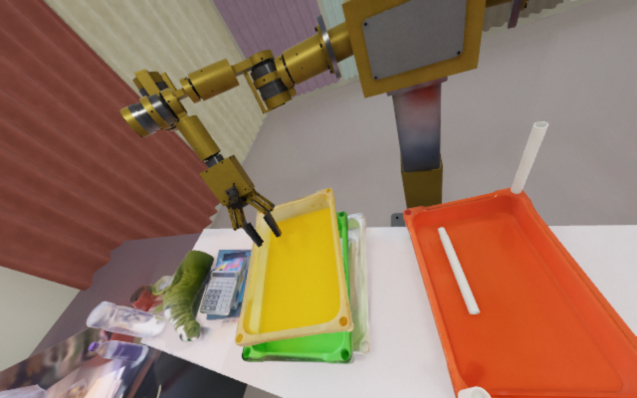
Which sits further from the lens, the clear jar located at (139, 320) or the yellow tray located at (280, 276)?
the clear jar
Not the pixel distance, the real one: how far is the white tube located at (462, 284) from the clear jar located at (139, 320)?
112.8cm
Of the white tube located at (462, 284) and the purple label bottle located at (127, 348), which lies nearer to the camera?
the white tube
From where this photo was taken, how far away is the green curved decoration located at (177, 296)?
89.6cm
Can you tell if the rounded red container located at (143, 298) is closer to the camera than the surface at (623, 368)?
no
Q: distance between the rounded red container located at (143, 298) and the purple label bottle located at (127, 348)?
18.3cm
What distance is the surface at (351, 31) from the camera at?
58.9cm
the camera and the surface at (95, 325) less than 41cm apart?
no
